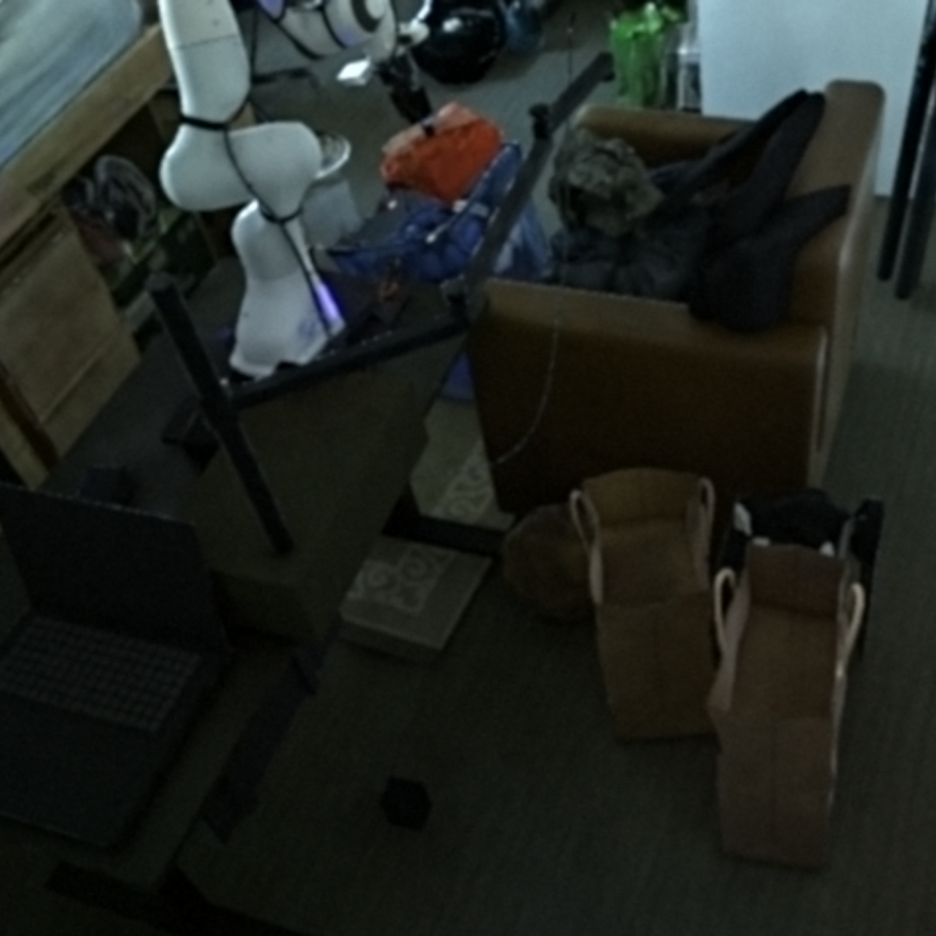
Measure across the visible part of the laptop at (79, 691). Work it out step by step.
Actual size ≈ 43.7 cm
Endpoints: (49, 830), (120, 508)
Apparent size = √((120 - 49)² + (830 - 508)²) = 330 px
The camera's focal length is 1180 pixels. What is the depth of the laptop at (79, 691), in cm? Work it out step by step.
Depth = focal length × actual size / apparent size = 1180 × 43.7 / 330 = 156.3 cm
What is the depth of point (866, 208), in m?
2.343
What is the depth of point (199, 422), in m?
2.010
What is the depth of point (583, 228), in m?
2.400
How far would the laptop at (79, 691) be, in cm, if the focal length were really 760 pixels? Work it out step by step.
Depth = focal length × actual size / apparent size = 760 × 43.7 / 330 = 100.6 cm
